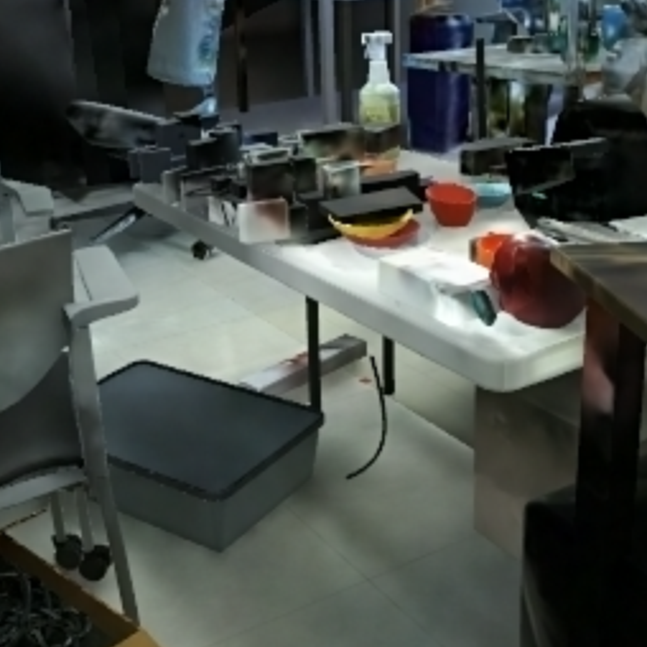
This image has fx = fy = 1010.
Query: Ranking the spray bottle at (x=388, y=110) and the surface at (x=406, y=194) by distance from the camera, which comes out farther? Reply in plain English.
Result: Probably the spray bottle at (x=388, y=110).
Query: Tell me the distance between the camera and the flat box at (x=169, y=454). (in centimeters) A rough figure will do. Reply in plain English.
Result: Around 199 cm.
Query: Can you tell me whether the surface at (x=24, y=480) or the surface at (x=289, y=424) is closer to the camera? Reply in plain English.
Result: Should be the surface at (x=24, y=480).
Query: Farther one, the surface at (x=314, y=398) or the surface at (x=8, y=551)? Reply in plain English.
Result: The surface at (x=314, y=398), it's more distant.
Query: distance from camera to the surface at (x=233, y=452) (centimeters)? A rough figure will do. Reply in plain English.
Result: Maybe 200 cm.
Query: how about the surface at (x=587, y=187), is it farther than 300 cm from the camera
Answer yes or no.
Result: no
